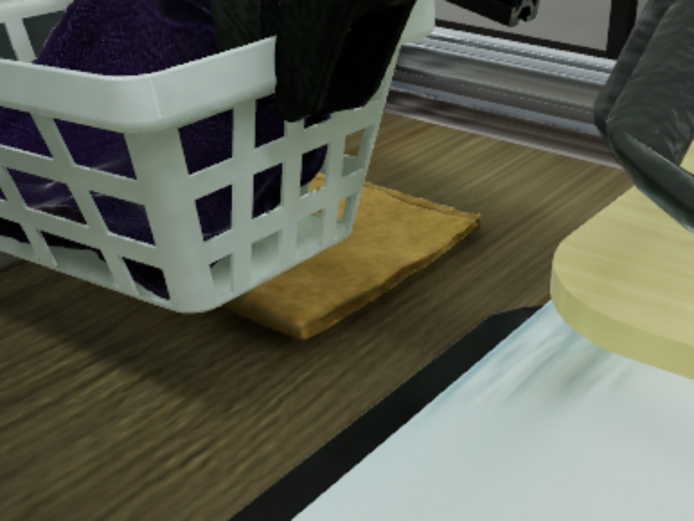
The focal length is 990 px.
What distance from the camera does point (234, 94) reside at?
0.206m

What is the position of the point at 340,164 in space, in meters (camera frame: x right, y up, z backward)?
(-0.001, 0.024, -0.255)

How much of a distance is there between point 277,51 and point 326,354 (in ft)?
0.379

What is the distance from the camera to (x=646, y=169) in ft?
0.280

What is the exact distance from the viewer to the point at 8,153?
24.2cm

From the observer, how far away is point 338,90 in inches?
8.84

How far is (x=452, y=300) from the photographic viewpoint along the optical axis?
32.9 centimetres

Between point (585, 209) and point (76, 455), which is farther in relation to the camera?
point (585, 209)

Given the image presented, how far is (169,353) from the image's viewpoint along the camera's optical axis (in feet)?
0.995

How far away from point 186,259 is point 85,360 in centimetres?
9.0

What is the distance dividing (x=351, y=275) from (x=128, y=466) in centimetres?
10.5

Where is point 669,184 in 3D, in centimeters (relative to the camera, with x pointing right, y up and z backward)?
(2.8, 0.7, -8.4)

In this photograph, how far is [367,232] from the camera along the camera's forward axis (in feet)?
1.192

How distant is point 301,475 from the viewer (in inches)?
4.44

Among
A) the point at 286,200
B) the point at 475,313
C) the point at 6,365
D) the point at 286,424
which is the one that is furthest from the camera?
the point at 475,313

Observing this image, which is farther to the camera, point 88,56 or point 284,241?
point 88,56

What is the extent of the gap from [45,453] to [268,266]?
0.074 m
